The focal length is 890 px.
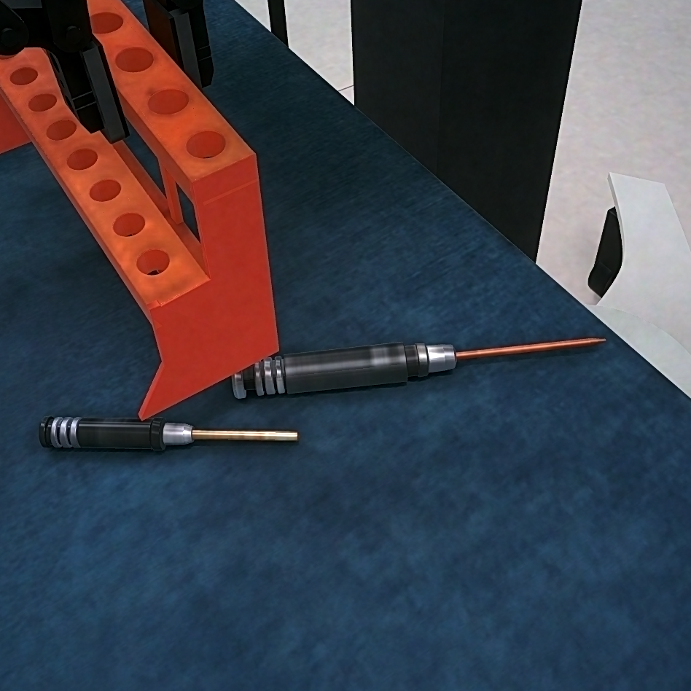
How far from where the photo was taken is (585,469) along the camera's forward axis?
358 mm

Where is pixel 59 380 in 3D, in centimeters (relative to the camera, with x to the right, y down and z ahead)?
(-12.8, 1.5, 39.7)

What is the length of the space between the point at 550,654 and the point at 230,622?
0.114m

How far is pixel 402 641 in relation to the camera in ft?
1.037

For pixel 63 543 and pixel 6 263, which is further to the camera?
pixel 6 263

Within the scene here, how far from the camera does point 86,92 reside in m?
0.286

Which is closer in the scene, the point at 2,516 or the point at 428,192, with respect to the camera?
the point at 2,516

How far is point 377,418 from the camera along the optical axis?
377 mm

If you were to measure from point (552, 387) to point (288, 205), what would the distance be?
6.72 inches

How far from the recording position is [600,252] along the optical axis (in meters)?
1.319

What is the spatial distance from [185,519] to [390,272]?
0.156 m

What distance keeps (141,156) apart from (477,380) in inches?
9.28

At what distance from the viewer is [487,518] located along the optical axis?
34.5 cm

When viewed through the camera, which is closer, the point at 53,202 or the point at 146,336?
the point at 146,336

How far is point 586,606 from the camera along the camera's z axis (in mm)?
321

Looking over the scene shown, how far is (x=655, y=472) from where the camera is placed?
1.166 ft

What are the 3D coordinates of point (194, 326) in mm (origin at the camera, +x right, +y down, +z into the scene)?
(-52, -7, 306)

